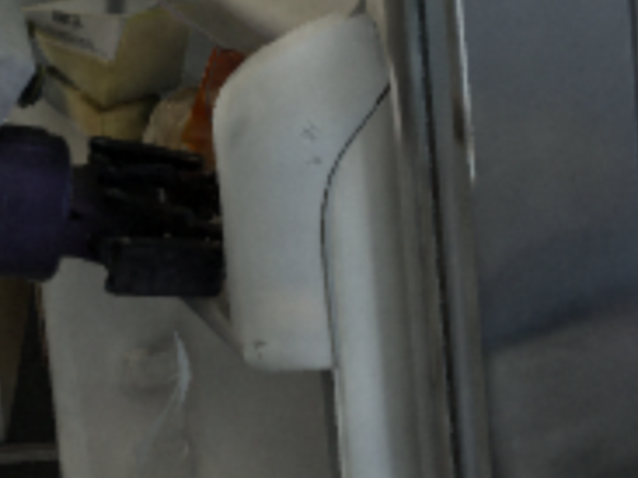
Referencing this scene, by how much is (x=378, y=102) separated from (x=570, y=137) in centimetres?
9.5

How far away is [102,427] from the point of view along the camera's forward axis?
287.0 cm

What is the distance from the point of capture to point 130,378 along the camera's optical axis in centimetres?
285.3

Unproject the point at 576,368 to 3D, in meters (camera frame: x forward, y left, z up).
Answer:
(2.462, -0.126, -0.063)

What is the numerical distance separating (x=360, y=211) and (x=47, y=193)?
159 millimetres

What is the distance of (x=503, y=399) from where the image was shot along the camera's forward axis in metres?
2.45

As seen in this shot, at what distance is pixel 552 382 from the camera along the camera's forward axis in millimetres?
2458

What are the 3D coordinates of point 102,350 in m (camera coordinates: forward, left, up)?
(2.852, 0.122, -0.063)

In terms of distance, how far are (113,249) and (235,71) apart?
0.11 m

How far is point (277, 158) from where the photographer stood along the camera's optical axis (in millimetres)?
2401

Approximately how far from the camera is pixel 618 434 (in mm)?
2486

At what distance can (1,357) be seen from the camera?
10.390 ft

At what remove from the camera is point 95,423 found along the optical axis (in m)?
2.87

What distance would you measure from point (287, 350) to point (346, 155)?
4.22 inches

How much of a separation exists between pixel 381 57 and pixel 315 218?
83 millimetres

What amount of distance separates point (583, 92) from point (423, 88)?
0.281 ft

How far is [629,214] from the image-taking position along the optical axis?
8.019 ft

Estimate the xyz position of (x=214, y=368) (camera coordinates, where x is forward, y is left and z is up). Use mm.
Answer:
(2840, 59, -73)
